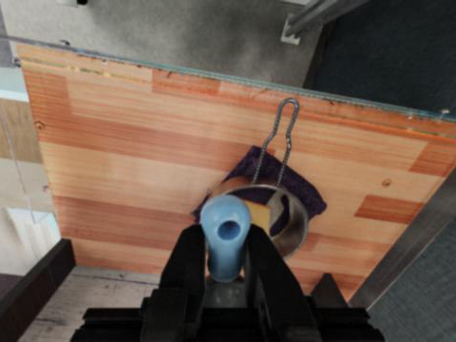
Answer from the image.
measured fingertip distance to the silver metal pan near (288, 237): 12cm
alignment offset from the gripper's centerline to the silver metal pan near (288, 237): right by 7cm, down by 7cm
